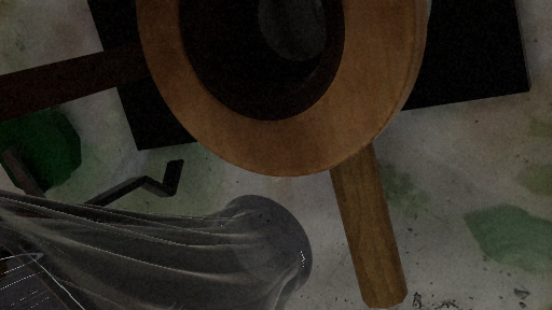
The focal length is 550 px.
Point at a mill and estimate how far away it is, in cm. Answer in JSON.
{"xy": [387, 284], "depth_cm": 22.3}
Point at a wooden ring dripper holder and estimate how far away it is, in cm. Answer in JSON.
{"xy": [211, 76], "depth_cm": 18.7}
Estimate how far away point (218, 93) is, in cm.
18.8
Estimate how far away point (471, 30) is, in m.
0.219
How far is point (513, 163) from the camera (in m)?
0.235
